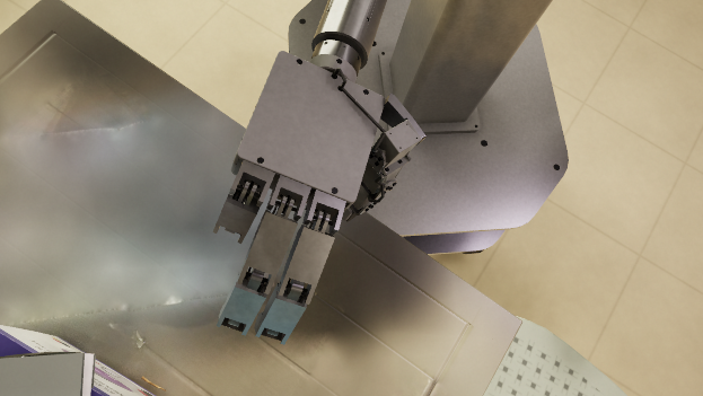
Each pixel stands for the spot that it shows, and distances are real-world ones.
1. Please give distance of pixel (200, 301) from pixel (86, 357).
0.6 ft
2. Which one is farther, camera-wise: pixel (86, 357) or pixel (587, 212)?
Pixel (587, 212)
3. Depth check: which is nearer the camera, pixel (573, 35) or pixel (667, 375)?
Pixel (667, 375)
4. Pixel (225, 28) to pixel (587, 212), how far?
3.6 ft
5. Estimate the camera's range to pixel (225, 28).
5.0 ft
